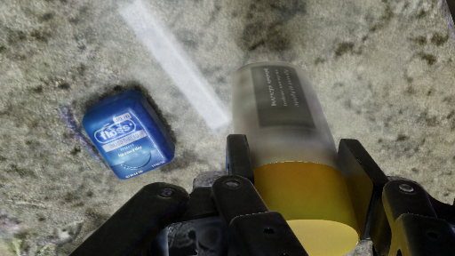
Query: left/right distance from the fingertips to the blue dental floss box seen at [118, 140]
(in centimeters)
Result: left 8.7 centimeters
Query: What's the remaining forward stroke to the blue dental floss box seen at [118, 140], in centimeters?
Result: ~9.0 centimeters
